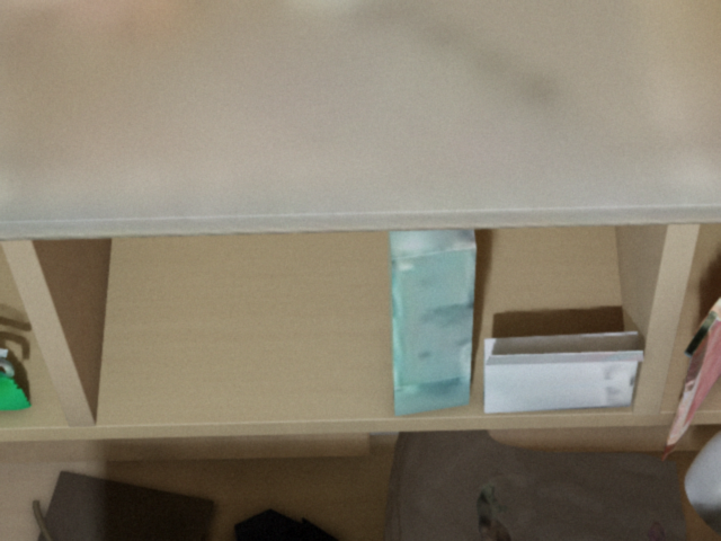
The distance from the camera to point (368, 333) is 128.0 cm.
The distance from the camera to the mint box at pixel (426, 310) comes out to 113.5 cm.
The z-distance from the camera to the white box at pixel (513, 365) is 118.3 cm.
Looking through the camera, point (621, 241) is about 128.1 cm away.
